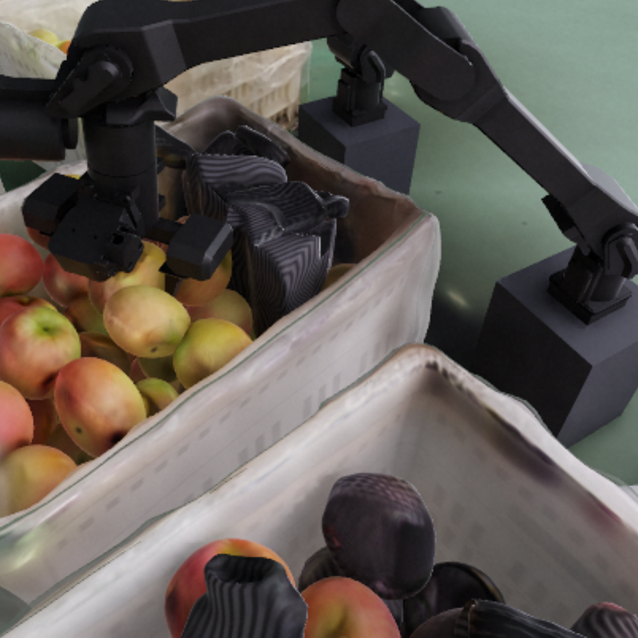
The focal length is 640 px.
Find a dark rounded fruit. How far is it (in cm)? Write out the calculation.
Position in the image: (373, 537)
Edge pixels: (323, 536), (434, 536)
Apparent span = 434 − 323 = 111 px
Real span ≈ 8.4 cm
Depth = focal length × real span ÷ apparent span = 640 × 8.4 ÷ 111 = 48.4 cm
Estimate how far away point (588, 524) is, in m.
0.454
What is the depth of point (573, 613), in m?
0.504
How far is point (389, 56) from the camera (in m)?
0.470
